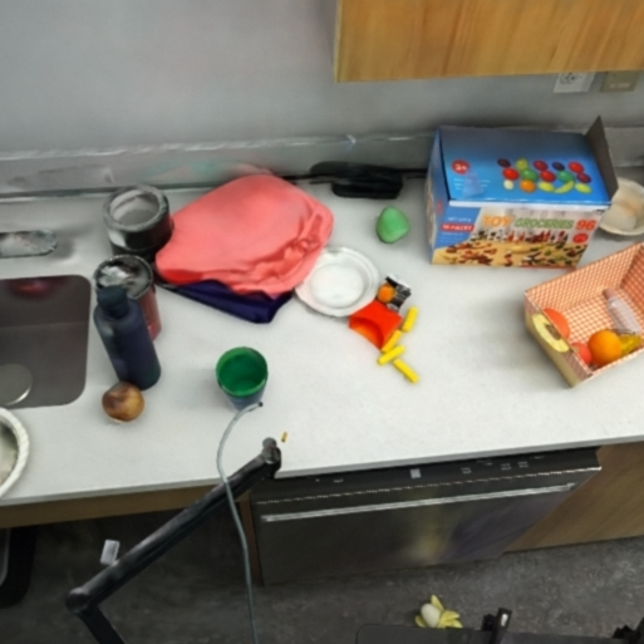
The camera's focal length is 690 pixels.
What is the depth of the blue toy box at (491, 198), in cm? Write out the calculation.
Physical span ≈ 34.6 cm
Opposite edges: (424, 203), (617, 189)
Span in pixels = √((617 − 424)² + (203 − 189)²) = 194 px
Depth = focal length × physical span / span in pixels = 690 × 34.6 / 194 = 123.1 cm
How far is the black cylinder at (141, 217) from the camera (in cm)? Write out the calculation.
Physical span ≈ 11.5 cm
Opposite edges: (102, 217), (170, 217)
Span in pixels = 170 − 102 = 68 px
Depth = focal length × physical span / span in pixels = 690 × 11.5 / 68 = 116.7 cm
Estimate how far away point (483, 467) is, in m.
1.18
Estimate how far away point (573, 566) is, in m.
1.90
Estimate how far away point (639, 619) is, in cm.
183.9
